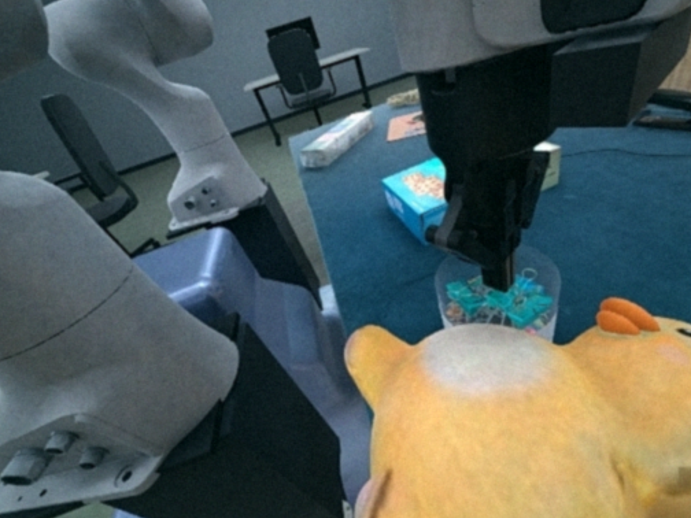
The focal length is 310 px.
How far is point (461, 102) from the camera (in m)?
0.150
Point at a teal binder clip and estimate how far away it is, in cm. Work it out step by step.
Pixel: (462, 293)
Edges: (447, 284), (477, 311)
Apparent size = √((477 - 447)² + (311 - 284)²) = 40 px
True size ≈ 3.5 cm
Depth = focal length × true size / apparent size = 310 × 3.5 / 40 = 27.1 cm
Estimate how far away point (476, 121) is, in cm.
15.3
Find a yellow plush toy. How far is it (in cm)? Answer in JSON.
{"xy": [510, 483], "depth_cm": 11.5}
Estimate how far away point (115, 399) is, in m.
0.237
